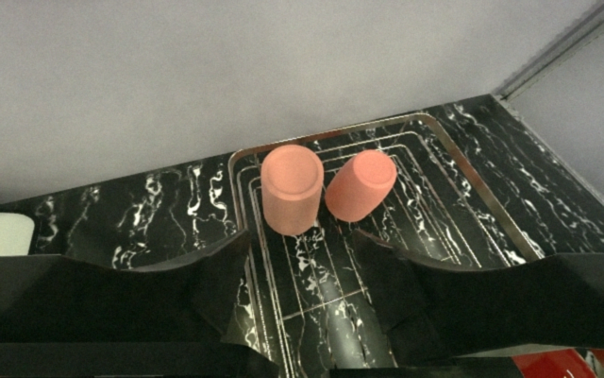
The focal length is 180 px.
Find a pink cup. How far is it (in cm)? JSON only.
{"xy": [290, 185], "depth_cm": 16.3}
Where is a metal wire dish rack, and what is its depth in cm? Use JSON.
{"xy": [494, 204], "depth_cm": 21.9}
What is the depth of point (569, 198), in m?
0.360
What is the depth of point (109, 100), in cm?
21.8
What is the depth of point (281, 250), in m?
0.288
